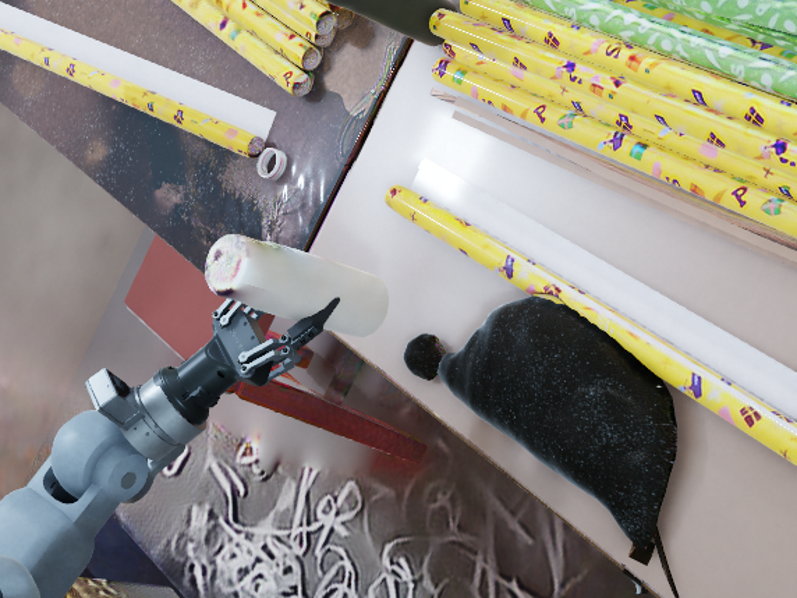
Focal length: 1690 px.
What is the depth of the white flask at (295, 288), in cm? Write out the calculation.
Actual size ≈ 6.7 cm
Opposite edges: (287, 317), (307, 252)
Size in the image = √((307 − 287)² + (317 − 252)²) = 68 px
Distance from the camera = focal length × actual size / size in the image = 1690 × 6.7 / 68 = 166.5 cm
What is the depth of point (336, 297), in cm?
165.0
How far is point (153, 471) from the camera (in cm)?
175.1
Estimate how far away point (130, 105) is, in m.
2.203
